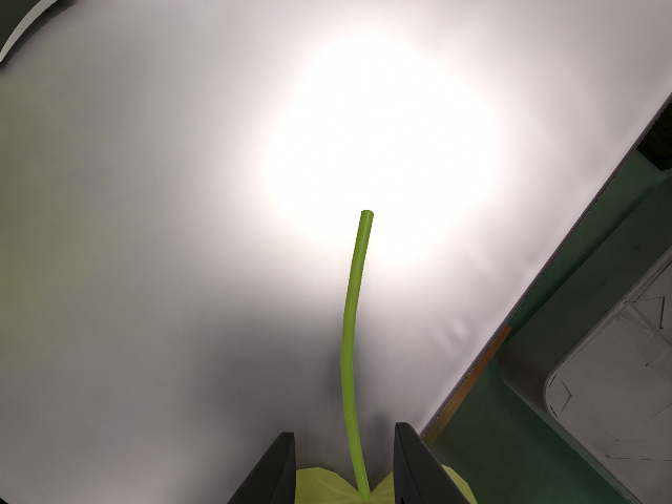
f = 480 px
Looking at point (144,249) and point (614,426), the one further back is point (614,426).
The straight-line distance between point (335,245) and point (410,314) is 0.028m.
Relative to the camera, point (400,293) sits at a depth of 0.129m.
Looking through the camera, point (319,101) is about 0.130m away.
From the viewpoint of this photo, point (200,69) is 0.130m away.
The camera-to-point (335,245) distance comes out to 0.129m.
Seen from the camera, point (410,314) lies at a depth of 0.129m.
